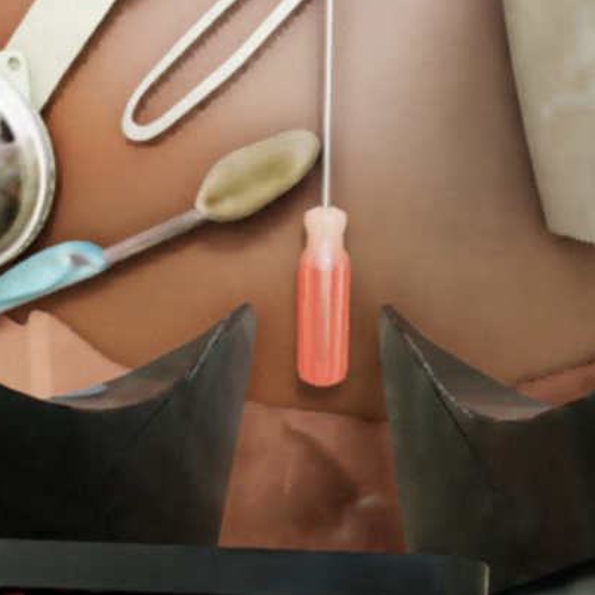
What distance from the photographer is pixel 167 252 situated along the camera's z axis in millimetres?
163

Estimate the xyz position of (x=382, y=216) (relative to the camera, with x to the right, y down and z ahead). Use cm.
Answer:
(2.9, -2.8, 15.4)

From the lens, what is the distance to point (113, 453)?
65 mm

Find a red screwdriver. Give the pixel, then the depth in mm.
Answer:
[327,265], 144 mm

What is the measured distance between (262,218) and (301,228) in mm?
14

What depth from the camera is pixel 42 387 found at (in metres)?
0.178

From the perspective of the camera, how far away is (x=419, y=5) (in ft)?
0.438

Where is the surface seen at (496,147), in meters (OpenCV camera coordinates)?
(0.066, -0.050, 0.144)

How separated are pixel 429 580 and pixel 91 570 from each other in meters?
0.020

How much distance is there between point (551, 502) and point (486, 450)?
0.016 meters

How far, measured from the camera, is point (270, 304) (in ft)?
0.543

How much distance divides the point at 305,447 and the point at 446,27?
152 millimetres

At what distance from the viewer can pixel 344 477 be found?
0.174 metres

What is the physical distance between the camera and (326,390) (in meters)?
0.173

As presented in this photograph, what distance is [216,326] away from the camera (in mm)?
123
